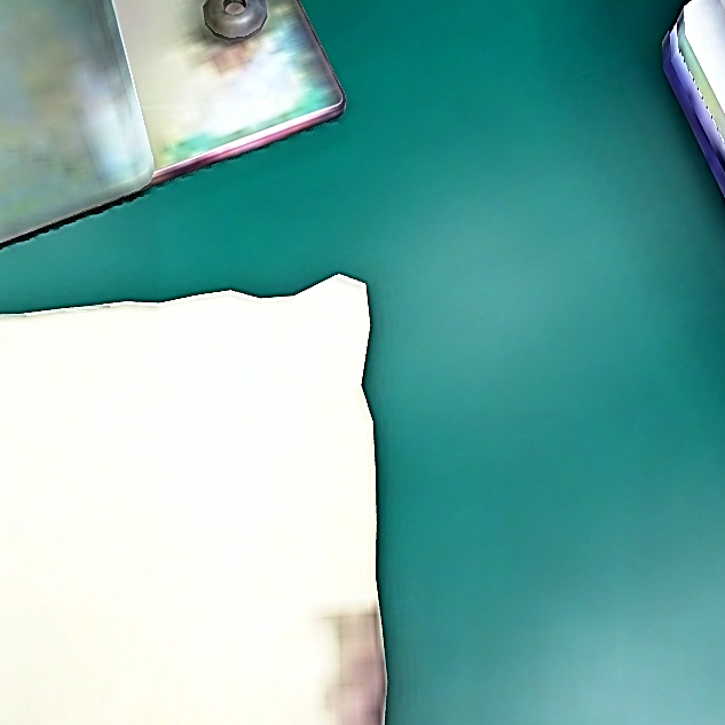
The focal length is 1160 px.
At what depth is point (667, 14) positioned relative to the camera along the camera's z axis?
0.607 feet

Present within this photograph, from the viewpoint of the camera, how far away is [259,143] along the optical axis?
0.173 m

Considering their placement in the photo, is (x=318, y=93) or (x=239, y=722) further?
(x=318, y=93)

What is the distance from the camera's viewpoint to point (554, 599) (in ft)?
0.512

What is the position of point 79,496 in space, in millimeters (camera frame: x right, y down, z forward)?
(-37, 17, 149)

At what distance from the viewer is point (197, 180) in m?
0.173

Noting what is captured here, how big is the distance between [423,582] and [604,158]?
0.069 meters

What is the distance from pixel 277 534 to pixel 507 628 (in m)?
0.033

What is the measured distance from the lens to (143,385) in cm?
15.5

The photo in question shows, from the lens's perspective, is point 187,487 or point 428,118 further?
point 428,118

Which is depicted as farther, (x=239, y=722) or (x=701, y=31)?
(x=701, y=31)

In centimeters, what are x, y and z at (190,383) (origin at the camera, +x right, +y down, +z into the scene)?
(-2.3, 0.3, 15.6)

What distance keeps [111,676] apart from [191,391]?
0.038 metres

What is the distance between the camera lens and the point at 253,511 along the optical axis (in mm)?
150

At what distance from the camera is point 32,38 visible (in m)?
0.127

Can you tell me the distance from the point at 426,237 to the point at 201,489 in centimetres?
5.1

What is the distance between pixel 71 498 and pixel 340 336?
0.042m

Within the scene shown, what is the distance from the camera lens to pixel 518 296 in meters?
0.169

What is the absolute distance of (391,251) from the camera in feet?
0.559

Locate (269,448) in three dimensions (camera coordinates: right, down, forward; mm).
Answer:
(-12, 11, 153)
